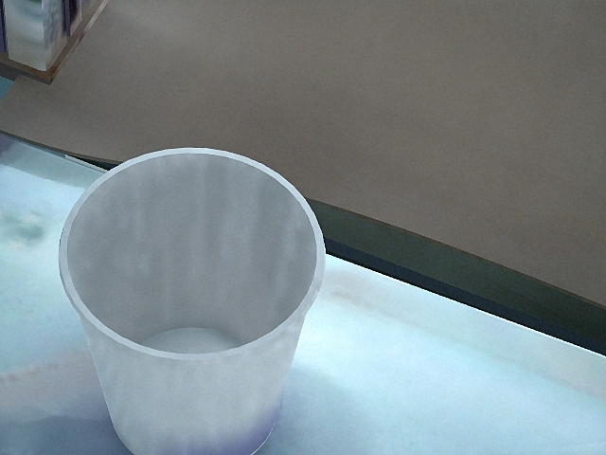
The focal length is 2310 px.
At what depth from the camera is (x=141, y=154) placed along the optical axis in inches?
30.28

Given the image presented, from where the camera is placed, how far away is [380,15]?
0.813 meters

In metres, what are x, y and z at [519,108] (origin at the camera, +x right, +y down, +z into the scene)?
(0.074, -0.041, 0.790)

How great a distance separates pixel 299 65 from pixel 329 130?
0.030m

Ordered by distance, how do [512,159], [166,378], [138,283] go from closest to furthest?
[166,378], [138,283], [512,159]

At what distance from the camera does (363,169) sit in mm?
770

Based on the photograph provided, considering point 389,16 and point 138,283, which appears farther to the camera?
point 389,16

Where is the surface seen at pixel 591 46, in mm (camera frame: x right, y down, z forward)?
(101, -63, 808)

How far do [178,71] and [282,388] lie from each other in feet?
0.471

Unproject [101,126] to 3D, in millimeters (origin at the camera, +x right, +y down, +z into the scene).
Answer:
(-67, -34, 776)

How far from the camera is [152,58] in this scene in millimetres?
796

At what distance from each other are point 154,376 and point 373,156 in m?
0.150

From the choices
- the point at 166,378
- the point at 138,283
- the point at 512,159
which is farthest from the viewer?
the point at 512,159

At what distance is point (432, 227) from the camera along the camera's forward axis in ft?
2.479

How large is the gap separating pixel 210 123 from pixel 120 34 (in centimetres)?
5.1

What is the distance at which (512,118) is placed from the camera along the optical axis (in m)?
0.787

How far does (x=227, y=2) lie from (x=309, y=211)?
0.164 m

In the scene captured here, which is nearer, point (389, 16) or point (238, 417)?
point (238, 417)

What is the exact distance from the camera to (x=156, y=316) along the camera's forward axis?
0.733 m

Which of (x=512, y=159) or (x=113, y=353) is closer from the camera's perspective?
(x=113, y=353)

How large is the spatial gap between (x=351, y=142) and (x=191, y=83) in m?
0.060

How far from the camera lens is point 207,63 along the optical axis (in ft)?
2.612

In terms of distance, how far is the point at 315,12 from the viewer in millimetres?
812
